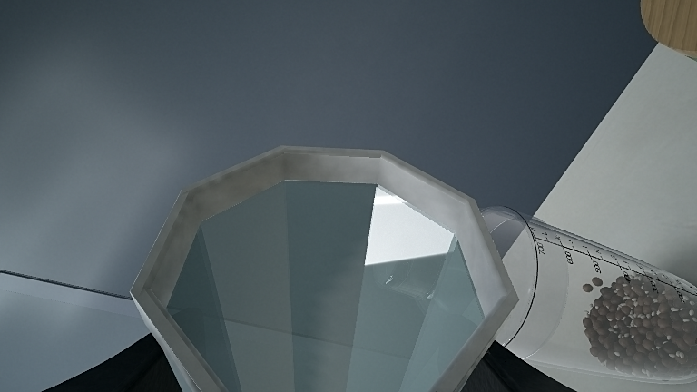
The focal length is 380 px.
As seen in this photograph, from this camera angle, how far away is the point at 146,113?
771 millimetres

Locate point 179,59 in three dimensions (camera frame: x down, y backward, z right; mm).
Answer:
(-257, -707, -319)

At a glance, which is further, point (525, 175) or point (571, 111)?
point (525, 175)

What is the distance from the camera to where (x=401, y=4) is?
0.654m

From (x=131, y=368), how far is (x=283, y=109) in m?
0.720

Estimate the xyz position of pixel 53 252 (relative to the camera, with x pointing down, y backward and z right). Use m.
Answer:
(0.151, -1.001, -0.788)

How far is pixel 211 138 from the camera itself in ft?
2.641

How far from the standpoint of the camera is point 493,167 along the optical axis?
2.801ft

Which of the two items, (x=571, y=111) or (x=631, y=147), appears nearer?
(x=631, y=147)

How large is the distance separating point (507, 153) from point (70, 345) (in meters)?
1.474

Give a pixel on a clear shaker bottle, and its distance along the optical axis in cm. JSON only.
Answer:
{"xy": [603, 335], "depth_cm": 20.3}

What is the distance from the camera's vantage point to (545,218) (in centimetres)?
41.7

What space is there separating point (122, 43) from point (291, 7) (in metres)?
0.322

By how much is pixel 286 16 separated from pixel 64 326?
3.934 ft

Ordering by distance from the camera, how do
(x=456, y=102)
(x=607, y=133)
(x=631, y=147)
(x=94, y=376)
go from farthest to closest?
1. (x=456, y=102)
2. (x=607, y=133)
3. (x=631, y=147)
4. (x=94, y=376)

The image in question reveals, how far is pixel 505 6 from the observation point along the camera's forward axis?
0.658 m

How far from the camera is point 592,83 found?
741 mm

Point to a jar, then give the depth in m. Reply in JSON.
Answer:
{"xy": [300, 308], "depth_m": 0.167}

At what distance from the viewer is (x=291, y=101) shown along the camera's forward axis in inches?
29.80
